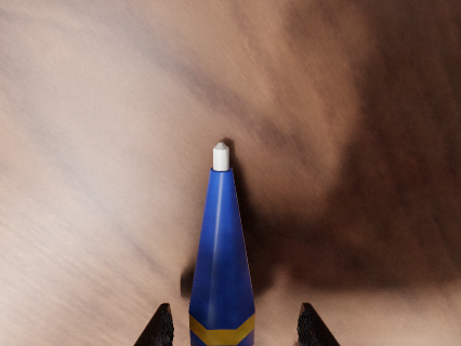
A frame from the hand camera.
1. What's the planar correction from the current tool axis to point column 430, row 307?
Right: 9.0 centimeters; down: 1.5 centimeters.
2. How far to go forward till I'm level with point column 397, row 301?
1.1 centimeters.
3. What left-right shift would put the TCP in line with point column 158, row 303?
Left: 3.4 centimeters.
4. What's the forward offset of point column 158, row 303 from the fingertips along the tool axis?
0.9 centimeters.
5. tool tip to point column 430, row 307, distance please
9.2 centimeters.
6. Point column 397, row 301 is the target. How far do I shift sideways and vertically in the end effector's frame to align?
Right: 7.4 centimeters; down: 1.0 centimeters.
